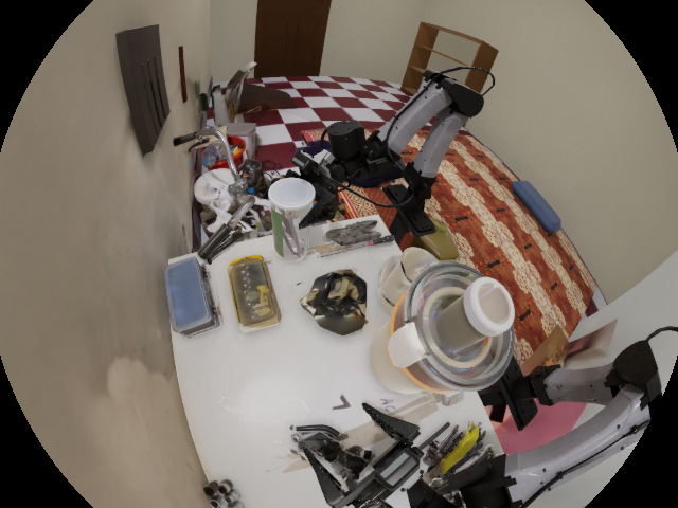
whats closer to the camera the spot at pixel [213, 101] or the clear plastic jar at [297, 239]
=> clear plastic jar at [297, 239]
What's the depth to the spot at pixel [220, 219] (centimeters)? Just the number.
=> 74.3
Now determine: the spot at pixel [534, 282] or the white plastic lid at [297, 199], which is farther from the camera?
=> spot at pixel [534, 282]
